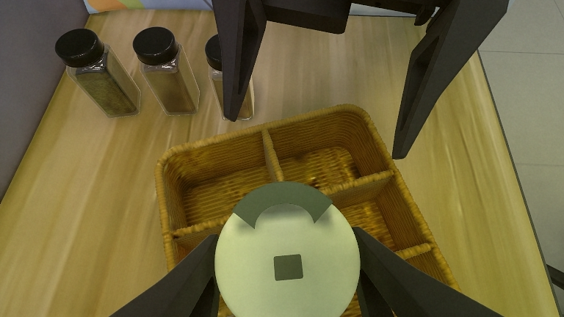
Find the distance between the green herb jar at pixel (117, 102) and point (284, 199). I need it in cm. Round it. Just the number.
34
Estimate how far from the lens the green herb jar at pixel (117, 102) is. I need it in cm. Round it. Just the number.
37
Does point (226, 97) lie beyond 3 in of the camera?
yes
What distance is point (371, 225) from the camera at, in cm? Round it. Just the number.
33
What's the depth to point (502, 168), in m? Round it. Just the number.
0.36
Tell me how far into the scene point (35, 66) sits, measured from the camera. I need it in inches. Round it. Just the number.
15
